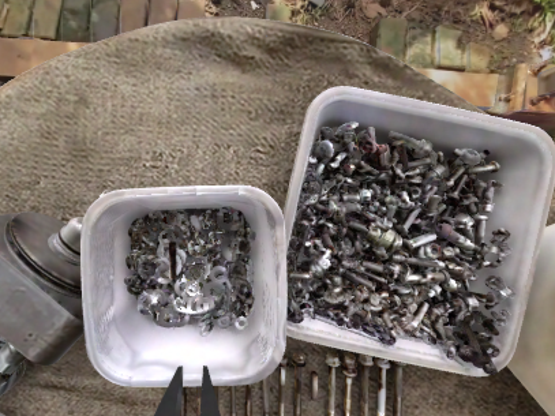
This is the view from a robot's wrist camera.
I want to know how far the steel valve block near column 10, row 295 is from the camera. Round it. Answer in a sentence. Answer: The distance between the camera and the steel valve block near column 10, row 295 comes out to 11cm.
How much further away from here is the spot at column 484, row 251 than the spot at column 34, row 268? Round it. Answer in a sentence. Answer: Behind the spot at column 34, row 268, at a greater camera distance, sits the spot at column 484, row 251, by 9cm.
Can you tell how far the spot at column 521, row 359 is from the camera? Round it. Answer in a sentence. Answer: From where the picture was taken, the spot at column 521, row 359 is about 21cm away.
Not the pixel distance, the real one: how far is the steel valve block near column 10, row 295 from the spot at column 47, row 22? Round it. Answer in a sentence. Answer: A straight line from the steel valve block near column 10, row 295 to the spot at column 47, row 22 would be 131cm long.
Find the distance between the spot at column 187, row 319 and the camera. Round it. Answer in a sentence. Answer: By my estimate, the spot at column 187, row 319 is 18cm from the camera.
